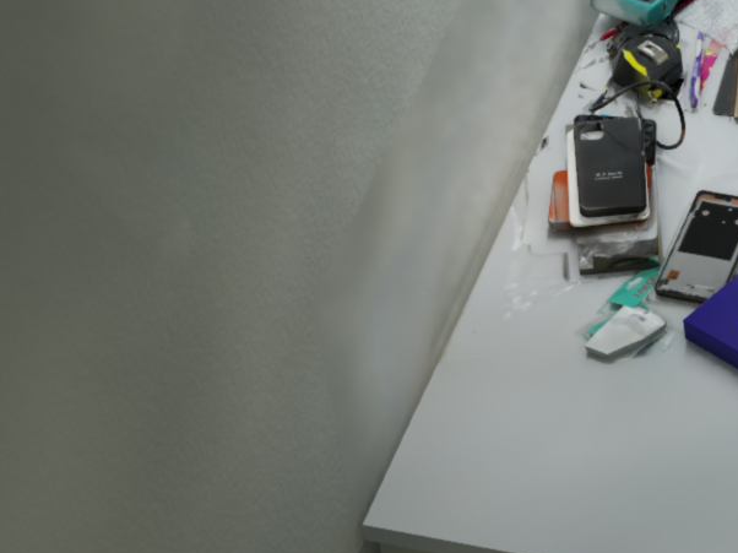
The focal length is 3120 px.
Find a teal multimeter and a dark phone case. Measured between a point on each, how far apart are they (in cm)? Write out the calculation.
Teal multimeter: pixel (635, 3), depth ≈ 371.8 cm
Dark phone case: pixel (597, 168), depth ≈ 355.6 cm
Gap across the image ≈ 21.0 cm
Depth gap = 371.8 − 355.6 = 16.2 cm
Straight-line distance = √(gap across the image² + depth gap²) = √(21.0² + 16.2²) = 26.5 cm
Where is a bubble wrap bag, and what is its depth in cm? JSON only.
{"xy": [721, 4], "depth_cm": 377.0}
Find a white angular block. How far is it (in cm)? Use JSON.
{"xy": [616, 341], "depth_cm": 339.9}
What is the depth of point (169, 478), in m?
2.785
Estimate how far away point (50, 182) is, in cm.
247.0
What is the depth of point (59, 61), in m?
2.454
